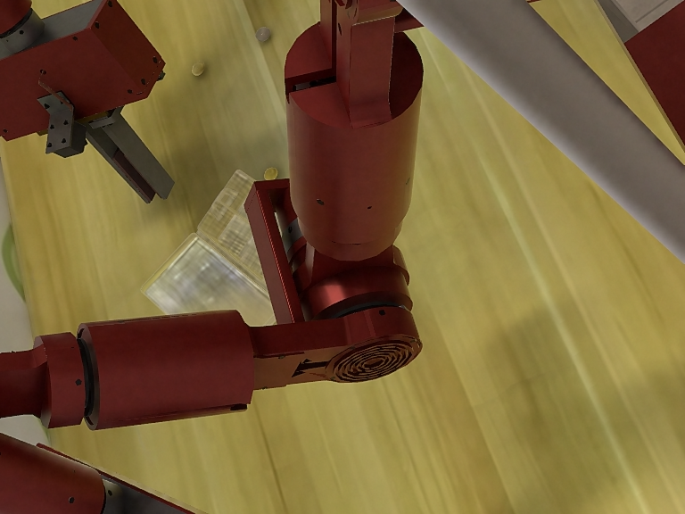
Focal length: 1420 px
Which has the lower depth value, pixel (264, 13) or pixel (451, 90)?
=> pixel (451, 90)
Which has the lower depth value, pixel (456, 448) or pixel (9, 497)?
=> pixel (9, 497)
Where along the depth axis is pixel (442, 465), counting from the camera? Answer in millimetres.
=> 1001
